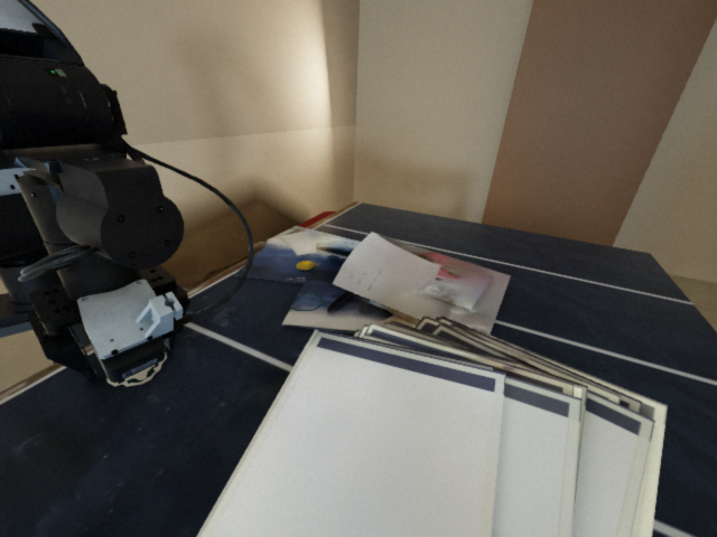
Question: Which of the stacked card near 546,508 or the white note near 389,279 is the shorter distance from the camera?
Answer: The stacked card

Question: Can you tell me whether the white rectangular sheet near 487,498 or the spot at 229,97 is closer to the camera?
Answer: The white rectangular sheet near 487,498

Question: For this image, determine the depth of the spot at 49,407. In centimetres, please.
Answer: About 30.1cm

Question: what is distance of the spot at 123,36 to the camera
In centimetres, please.
Answer: About 103.2cm

Question: Roughly how far is the stacked card near 546,508 from the white note near 389,279 in the actual scene in centimetres?
Answer: About 31.7cm

